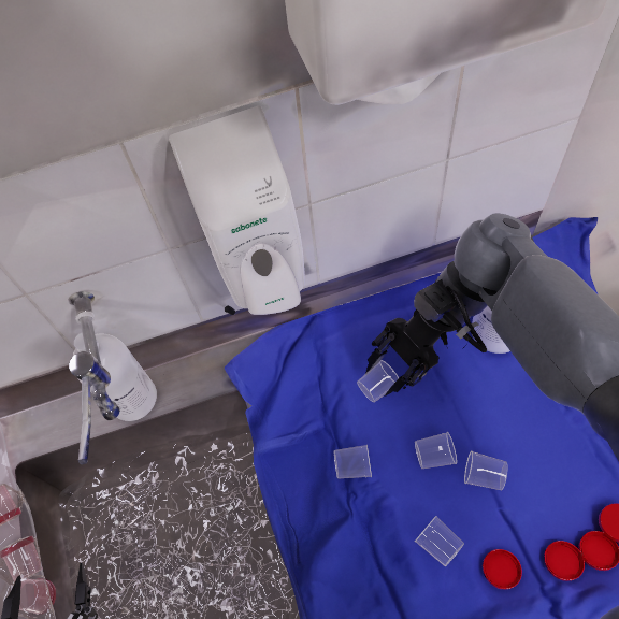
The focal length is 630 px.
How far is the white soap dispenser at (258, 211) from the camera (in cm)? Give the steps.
True size: about 10.2 cm
Edge pixels: (204, 231), (292, 200)
Size in the image = sqrt((292 - 204)^2 + (231 - 200)^2) = 93 px
Depth = focal length * true size / size in the image = 630 * 10.2 / 93 = 69.1 cm
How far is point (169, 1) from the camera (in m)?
0.584
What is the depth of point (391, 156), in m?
0.847
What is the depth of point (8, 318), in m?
0.894
